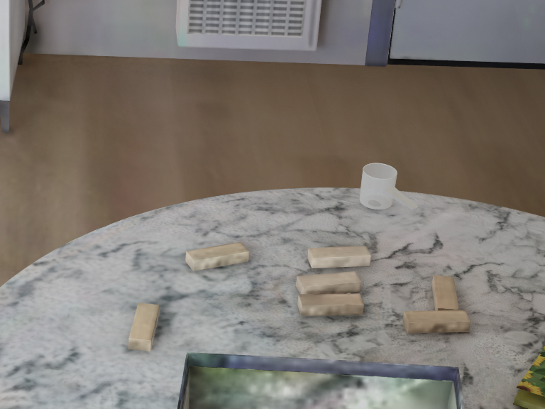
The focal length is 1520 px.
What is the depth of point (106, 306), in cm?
177.7
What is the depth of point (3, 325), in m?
1.725
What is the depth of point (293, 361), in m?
1.506
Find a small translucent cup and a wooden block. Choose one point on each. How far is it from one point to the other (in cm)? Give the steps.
Small translucent cup: at (373, 189), depth ≈ 202.0 cm
Wooden block: at (230, 255), depth ≈ 187.4 cm
Difference in the image plane ≈ 20.3 cm
Depth difference = 202.0 − 187.4 = 14.6 cm
Distance = √(difference in the image plane² + depth difference²) = √(20.3² + 14.6²) = 25.0 cm
